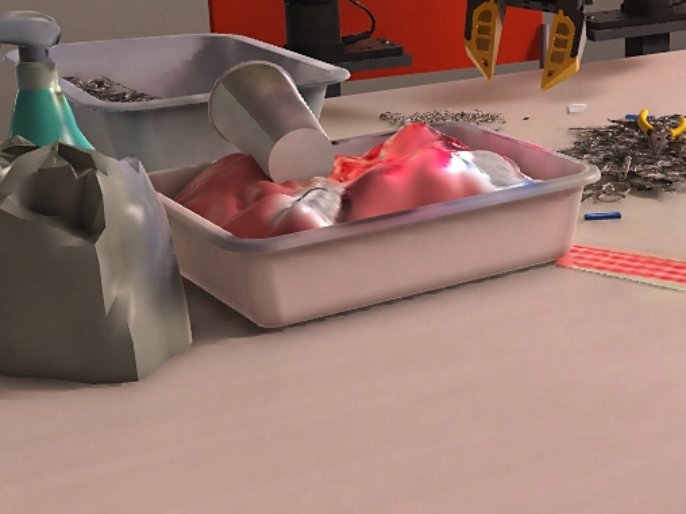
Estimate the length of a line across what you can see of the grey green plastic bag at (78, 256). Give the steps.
Actual size ~ 14.7 cm
Opposite edges: (75, 381), (81, 147)
Apparent size = sqrt((81 - 75)**2 + (381 - 147)**2) = 234 px
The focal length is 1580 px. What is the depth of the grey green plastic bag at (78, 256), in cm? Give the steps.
Distance from the camera = focal length * actual size / apparent size = 1580 * 14.7 / 234 = 99.3 cm
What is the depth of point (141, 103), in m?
1.279
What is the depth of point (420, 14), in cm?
217.3
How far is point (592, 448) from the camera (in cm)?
88.3
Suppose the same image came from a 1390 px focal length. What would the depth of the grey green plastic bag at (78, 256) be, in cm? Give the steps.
Distance from the camera = focal length * actual size / apparent size = 1390 * 14.7 / 234 = 87.3 cm
